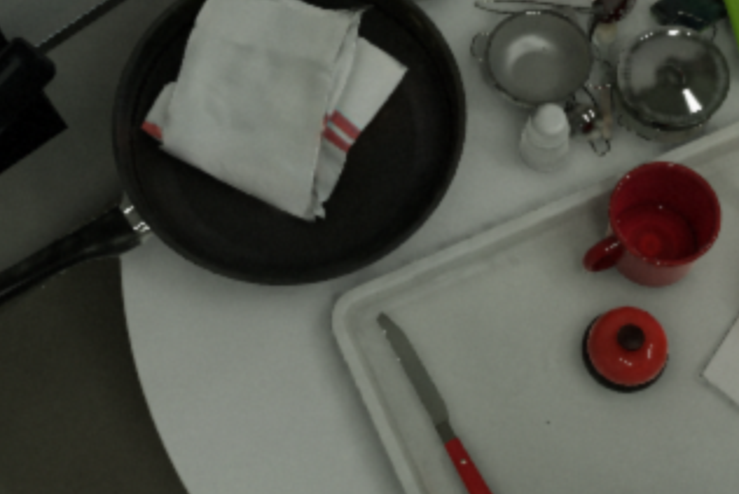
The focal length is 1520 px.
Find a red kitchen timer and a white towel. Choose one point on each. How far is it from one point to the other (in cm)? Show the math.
Red kitchen timer: pixel (611, 338), depth ≈ 124.3 cm
White towel: pixel (298, 64), depth ≈ 129.7 cm
Gap across the image ≈ 34.4 cm
Depth gap = 129.7 - 124.3 = 5.4 cm
Total distance = √(gap across the image² + depth gap²) = √(34.4² + 5.4²) = 34.8 cm
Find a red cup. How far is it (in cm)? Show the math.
Location: (639, 232)
Edge pixels: (633, 282), (687, 166)
Span in the image = √((687 - 633)² + (282 - 166)²) = 128 px
True span ≈ 11.2 cm
Depth = focal length · true span / span in the image = 1520 · 11.2 / 128 = 133.0 cm
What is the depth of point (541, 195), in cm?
134.3
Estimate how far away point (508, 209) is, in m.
1.340
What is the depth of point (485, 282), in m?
1.309
